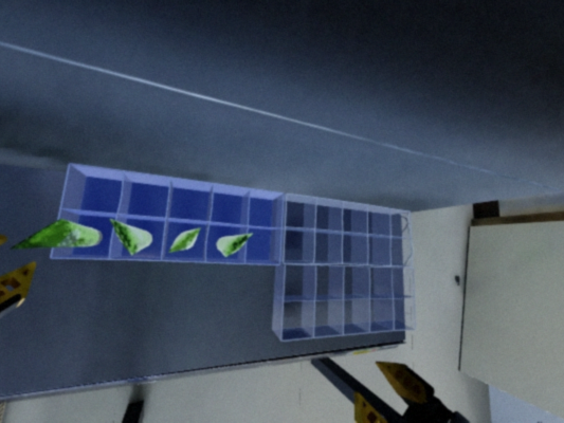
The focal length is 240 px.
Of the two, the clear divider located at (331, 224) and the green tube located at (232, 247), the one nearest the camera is the green tube.
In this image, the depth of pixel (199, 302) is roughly 412 millimetres.
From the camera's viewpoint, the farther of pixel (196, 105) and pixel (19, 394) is pixel (19, 394).
